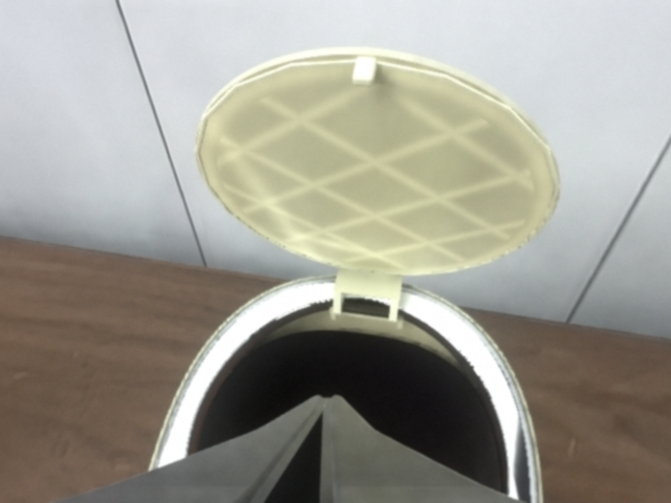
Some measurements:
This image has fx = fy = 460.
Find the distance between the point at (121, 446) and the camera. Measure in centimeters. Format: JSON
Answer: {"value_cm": 29.5}
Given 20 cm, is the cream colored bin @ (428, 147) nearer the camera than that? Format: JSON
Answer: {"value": true}
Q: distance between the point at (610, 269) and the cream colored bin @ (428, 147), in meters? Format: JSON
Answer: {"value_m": 0.355}
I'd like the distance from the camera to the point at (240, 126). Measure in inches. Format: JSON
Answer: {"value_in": 4.5}
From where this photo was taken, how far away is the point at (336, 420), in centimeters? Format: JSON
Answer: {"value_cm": 6.3}
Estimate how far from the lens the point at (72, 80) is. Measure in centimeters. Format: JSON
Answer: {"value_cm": 40.4}
